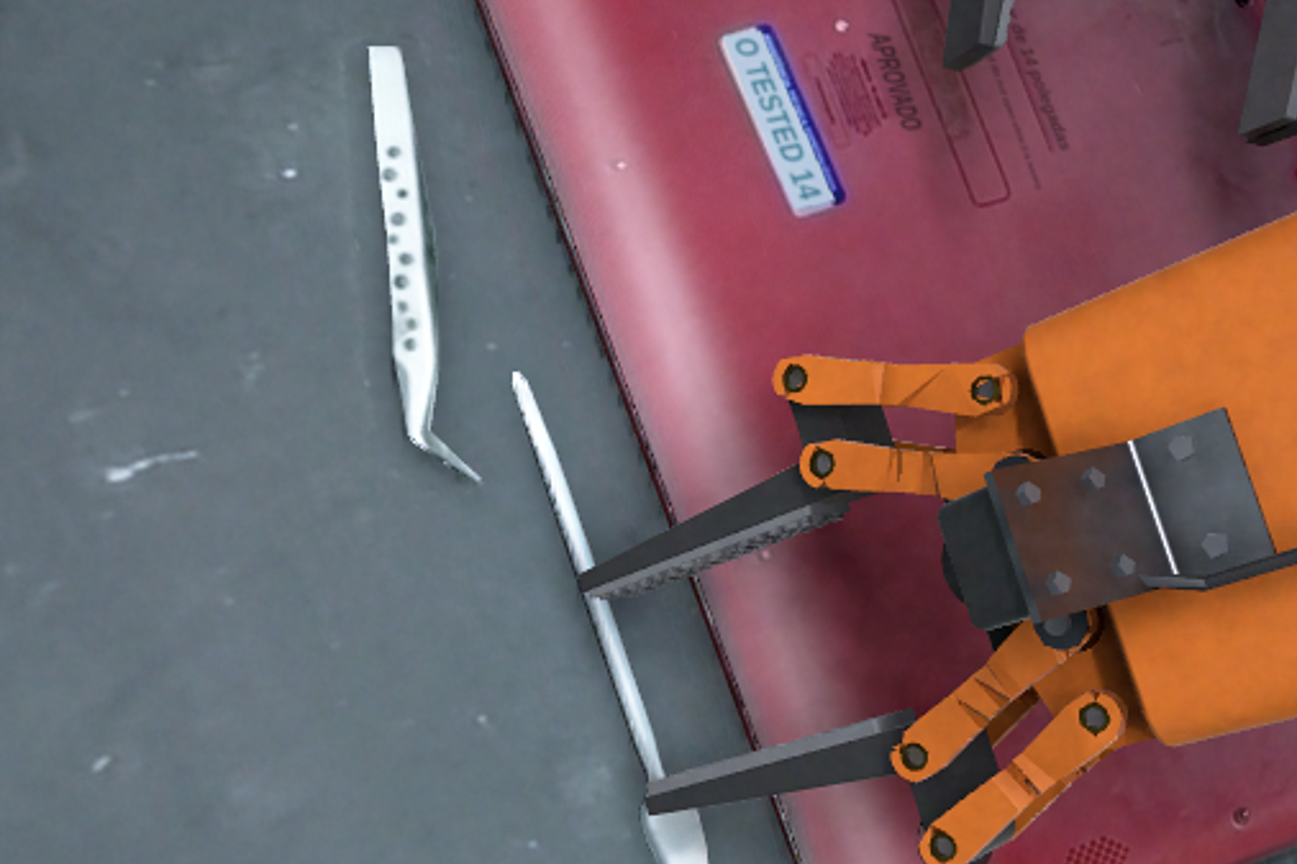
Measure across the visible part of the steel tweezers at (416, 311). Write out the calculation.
Real span ~ 11.2 cm
Edge pixels: (369, 56), (446, 466)
Span in the image = sqrt((446 - 369)**2 + (466 - 56)**2) = 417 px
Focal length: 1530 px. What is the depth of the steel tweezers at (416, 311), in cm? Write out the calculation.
Depth = focal length * real span / span in the image = 1530 * 11.2 / 417 = 41.1 cm
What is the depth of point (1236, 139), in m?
0.429
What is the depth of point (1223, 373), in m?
0.268
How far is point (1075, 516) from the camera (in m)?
0.267
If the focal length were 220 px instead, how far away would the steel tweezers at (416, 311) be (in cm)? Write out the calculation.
Depth = focal length * real span / span in the image = 220 * 11.2 / 417 = 5.9 cm
